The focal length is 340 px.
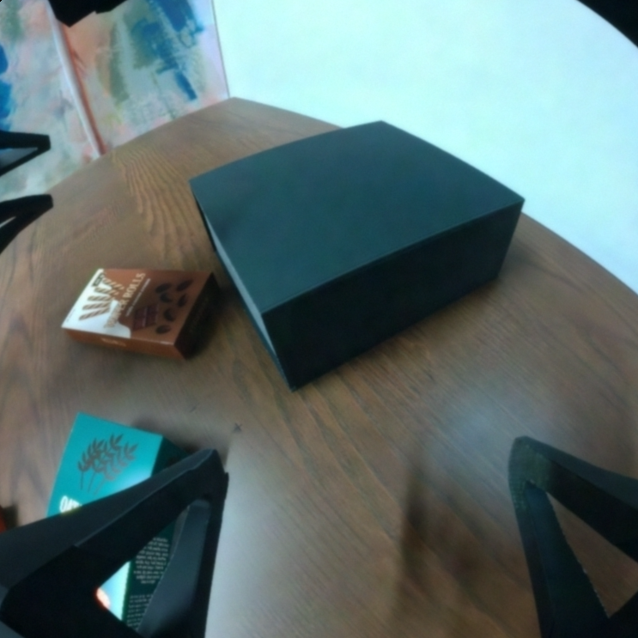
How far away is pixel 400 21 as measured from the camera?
36.6 centimetres

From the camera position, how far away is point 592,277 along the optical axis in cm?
26.3

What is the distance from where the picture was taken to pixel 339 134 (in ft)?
0.96

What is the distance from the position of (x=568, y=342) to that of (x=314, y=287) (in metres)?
0.21

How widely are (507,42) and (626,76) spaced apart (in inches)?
5.81

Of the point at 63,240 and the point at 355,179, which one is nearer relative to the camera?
the point at 355,179

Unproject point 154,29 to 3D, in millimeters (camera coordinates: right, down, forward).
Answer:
(-497, -823, 666)

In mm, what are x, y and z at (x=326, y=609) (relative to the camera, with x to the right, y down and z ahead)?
(-1, 155, 139)

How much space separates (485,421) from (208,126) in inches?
28.02

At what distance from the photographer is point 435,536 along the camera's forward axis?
15.7 cm

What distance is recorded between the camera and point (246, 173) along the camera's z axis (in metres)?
0.26

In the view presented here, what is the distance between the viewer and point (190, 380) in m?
0.24

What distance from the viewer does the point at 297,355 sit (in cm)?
20.1

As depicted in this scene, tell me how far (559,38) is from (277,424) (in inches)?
18.33

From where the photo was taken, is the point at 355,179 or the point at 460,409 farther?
the point at 355,179

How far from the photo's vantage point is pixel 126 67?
0.70m

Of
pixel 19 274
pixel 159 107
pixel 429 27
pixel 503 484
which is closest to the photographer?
pixel 503 484
